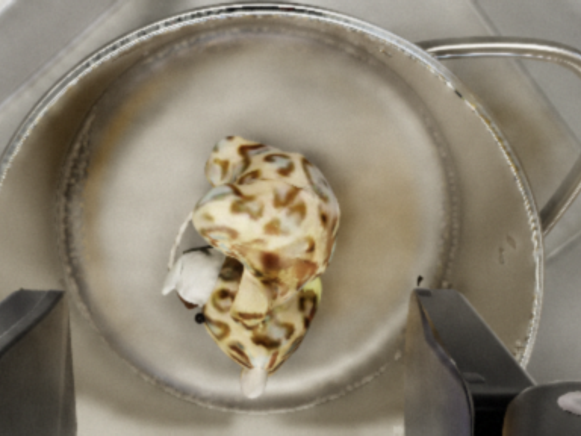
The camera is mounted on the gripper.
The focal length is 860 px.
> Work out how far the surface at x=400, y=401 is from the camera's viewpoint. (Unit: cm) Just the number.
24.3
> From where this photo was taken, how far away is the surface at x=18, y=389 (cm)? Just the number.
8.6
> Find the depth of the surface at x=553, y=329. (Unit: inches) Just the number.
9.5
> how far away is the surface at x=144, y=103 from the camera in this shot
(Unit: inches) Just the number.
9.5
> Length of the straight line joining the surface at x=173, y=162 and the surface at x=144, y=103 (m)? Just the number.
0.019
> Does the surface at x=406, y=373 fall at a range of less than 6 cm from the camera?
no
